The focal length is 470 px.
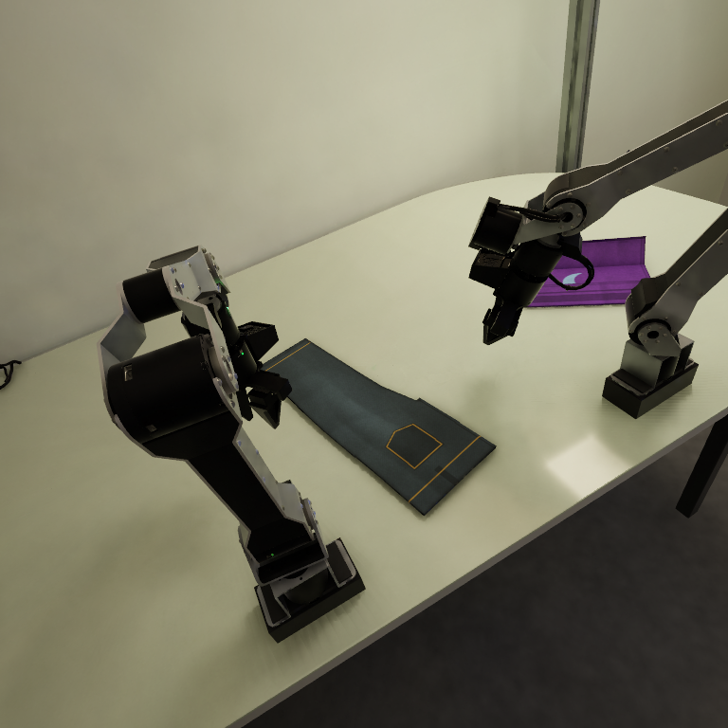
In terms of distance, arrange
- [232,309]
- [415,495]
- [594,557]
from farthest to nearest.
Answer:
[594,557], [232,309], [415,495]

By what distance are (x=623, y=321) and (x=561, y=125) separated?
0.826 m

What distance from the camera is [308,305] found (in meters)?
1.109

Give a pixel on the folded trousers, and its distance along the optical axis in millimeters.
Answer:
[410, 458], 714 millimeters

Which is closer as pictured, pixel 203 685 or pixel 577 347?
pixel 203 685

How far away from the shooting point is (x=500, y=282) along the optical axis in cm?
67.8

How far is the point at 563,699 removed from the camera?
1.068 metres

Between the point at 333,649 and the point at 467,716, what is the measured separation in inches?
30.22

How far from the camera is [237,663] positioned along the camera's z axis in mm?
553

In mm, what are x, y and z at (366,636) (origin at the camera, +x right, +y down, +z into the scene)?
(3, 320, 549)

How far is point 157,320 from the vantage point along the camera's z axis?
118.7cm

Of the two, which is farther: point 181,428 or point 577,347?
point 577,347

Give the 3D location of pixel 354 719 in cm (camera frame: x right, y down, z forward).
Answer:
(-2.1, 84.8, 111.1)

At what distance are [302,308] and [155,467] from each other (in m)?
0.479

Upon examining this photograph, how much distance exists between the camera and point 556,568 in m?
1.282

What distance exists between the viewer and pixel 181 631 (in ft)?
1.945

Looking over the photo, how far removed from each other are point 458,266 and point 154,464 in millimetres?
779

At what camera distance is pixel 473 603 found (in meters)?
1.254
